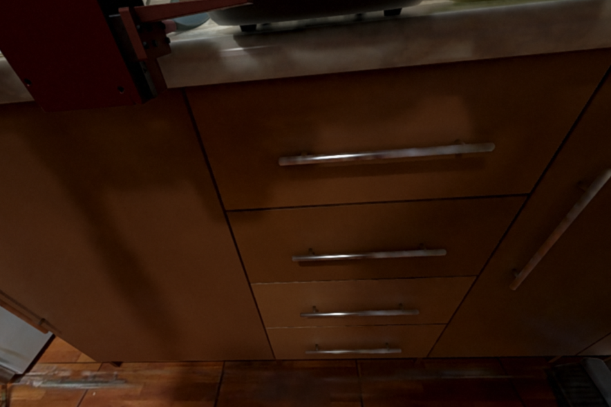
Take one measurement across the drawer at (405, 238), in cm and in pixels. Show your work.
Real span ≈ 44.4 cm
Edge pixels: (238, 248), (503, 233)
Span in the image = sqrt((503 - 238)^2 + (248 - 233)^2) = 265 px
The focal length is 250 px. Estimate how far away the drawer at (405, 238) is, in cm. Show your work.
Distance from the camera = focal length * real span / span in the image = 250 * 44.4 / 265 = 41.9 cm
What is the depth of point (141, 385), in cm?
84.2
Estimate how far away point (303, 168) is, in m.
0.338
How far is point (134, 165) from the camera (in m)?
0.341
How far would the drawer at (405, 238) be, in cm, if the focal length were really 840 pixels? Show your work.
Distance from the camera = focal length * real span / span in the image = 840 * 44.4 / 265 = 140.7 cm
